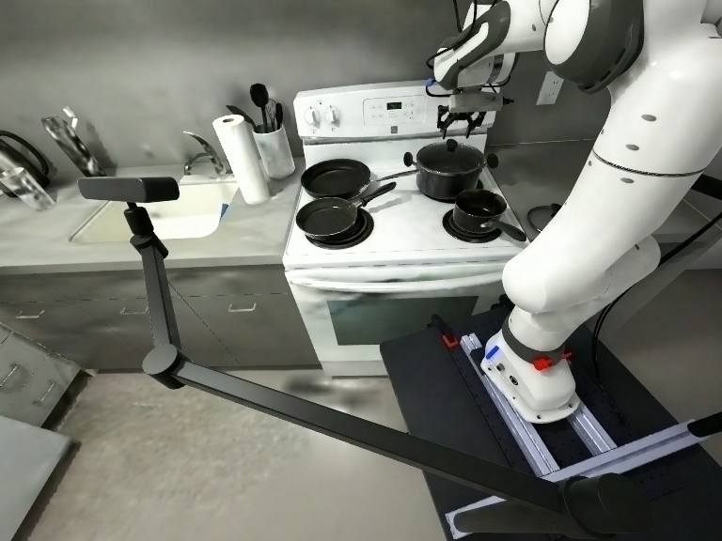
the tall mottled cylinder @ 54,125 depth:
108.4 cm
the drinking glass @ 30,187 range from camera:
111.4 cm
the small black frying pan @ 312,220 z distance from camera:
99.4 cm
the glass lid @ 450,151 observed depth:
98.7 cm
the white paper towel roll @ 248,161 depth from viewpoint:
98.2 cm
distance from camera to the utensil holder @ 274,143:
111.3 cm
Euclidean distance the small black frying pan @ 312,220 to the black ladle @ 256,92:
50.9 cm
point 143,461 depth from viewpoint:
135.6 cm
